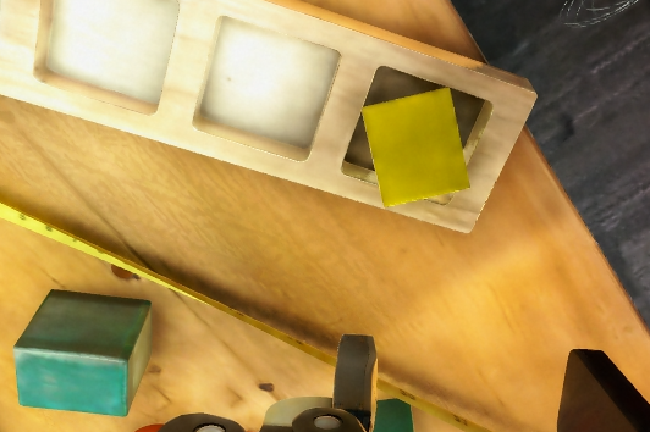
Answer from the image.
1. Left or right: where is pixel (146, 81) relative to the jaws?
Left.
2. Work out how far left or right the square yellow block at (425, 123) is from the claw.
3 mm to the left.
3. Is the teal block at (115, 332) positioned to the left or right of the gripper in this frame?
Left.
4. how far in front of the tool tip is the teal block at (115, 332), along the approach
Approx. 94 mm.
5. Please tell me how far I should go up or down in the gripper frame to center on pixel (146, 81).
55 mm up.
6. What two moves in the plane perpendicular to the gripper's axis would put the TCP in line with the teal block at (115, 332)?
112 mm to the left, 34 mm down.
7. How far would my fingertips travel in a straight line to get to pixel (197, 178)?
Approx. 136 mm.
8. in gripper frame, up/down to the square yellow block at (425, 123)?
44 mm up.
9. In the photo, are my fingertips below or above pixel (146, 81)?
Below.
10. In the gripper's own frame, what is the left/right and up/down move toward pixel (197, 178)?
81 mm to the left, 20 mm up.
